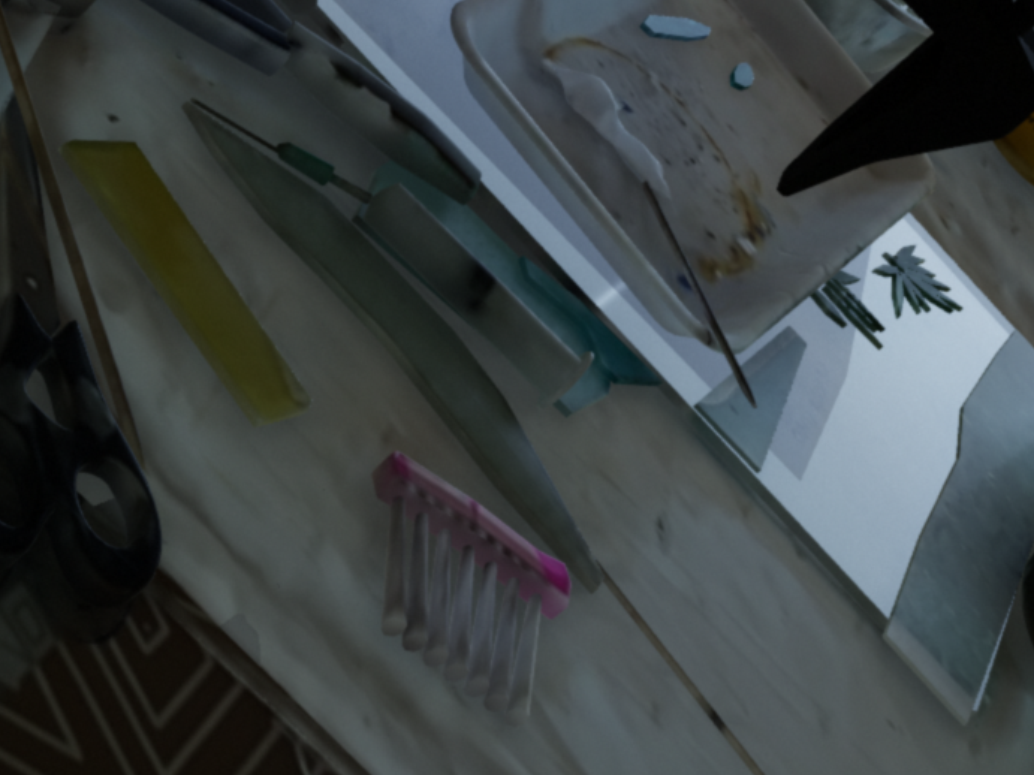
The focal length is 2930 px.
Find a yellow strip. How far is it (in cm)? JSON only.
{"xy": [226, 331], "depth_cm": 80.8}
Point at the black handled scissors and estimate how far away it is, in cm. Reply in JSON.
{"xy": [26, 341], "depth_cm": 73.3}
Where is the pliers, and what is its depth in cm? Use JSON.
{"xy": [231, 14], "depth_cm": 88.8}
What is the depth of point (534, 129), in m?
0.971
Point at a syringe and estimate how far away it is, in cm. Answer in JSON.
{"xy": [509, 328], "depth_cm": 89.8}
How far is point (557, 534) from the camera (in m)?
0.872
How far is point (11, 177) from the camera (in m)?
0.776
